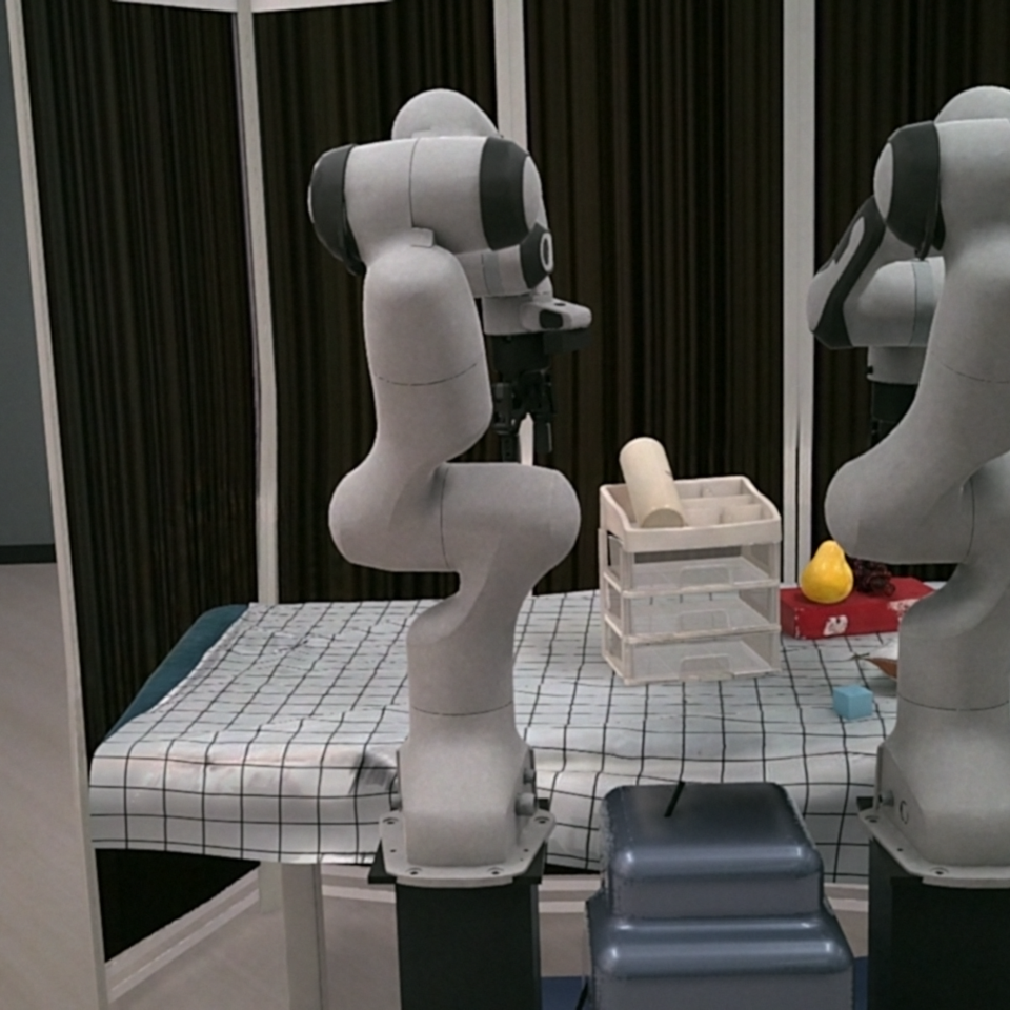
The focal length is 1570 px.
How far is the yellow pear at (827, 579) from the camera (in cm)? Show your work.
Actual size: about 7.8 cm
Opposite edges: (813, 600), (843, 556)
Size in the image = sqrt((843 - 813)^2 + (600 - 556)^2) = 53 px
Distance = focal length * actual size / size in the image = 1570 * 7.8 / 53 = 231.1 cm
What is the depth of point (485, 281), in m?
1.84
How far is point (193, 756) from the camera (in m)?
1.93
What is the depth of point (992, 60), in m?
2.58
